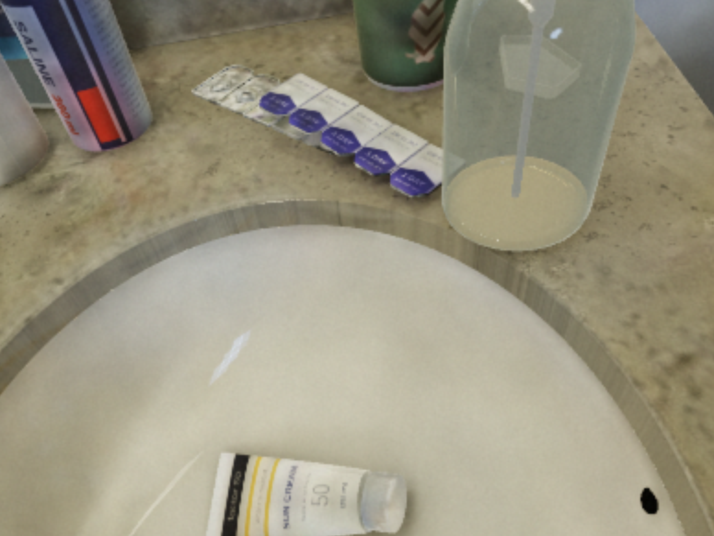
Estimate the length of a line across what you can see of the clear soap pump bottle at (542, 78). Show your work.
Real size: about 7.3 cm
Endpoints: (443, 77), (625, 80)
Size in pixels = sqrt((625 - 443)^2 + (80 - 77)^2) = 182 px
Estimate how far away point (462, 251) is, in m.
0.338
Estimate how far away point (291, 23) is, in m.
0.506
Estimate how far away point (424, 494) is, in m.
0.376
